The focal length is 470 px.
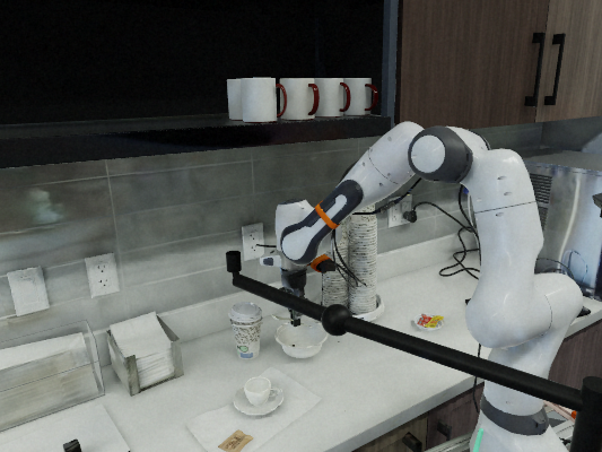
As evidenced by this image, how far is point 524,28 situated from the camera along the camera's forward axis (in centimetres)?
136.1

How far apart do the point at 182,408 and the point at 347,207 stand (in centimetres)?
62.3

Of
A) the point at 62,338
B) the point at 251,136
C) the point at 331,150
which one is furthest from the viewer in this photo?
the point at 331,150

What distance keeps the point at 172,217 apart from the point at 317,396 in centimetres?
61.8

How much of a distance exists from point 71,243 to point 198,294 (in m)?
0.381

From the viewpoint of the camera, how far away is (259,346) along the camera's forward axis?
1327mm

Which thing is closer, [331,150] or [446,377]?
[446,377]

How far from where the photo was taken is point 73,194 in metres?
1.173

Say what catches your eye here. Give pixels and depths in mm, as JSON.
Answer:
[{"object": "napkin holder", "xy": [132, 387], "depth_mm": 1172}, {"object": "mug", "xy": [255, 102], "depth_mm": 1030}, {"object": "white napkin", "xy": [209, 428], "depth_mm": 1055}]

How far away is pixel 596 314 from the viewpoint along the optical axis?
1516 millimetres

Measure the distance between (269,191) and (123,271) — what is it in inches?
18.78

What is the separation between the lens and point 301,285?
4.074ft

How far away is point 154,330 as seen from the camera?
1284 millimetres

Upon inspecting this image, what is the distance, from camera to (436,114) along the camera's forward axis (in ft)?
4.139

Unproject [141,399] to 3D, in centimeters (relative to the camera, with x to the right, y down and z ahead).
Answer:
(-39.1, 42.6, 116.5)

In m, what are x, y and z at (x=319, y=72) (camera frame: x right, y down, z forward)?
(0.055, -0.462, 1.410)

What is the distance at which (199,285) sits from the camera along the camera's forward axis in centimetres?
141.0

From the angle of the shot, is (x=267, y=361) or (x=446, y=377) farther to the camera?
(x=267, y=361)
